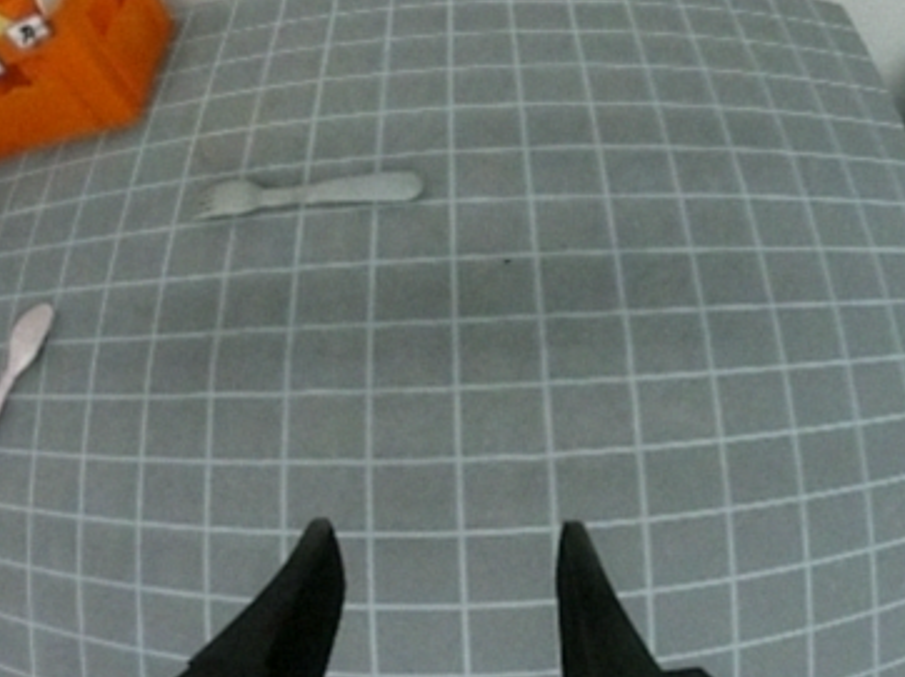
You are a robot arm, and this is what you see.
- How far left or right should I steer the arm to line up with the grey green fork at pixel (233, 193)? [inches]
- 6.1 in to the left.
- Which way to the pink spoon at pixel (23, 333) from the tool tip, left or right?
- Left.
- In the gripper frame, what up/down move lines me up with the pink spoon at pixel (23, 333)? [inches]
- 1.9 in down.
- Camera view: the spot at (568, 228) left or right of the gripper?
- Right.
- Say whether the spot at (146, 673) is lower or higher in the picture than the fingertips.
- Lower.
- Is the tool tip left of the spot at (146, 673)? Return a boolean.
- False
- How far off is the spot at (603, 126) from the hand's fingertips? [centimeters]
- 31.7 cm.
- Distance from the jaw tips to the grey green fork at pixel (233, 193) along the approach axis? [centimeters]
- 25.3 cm.
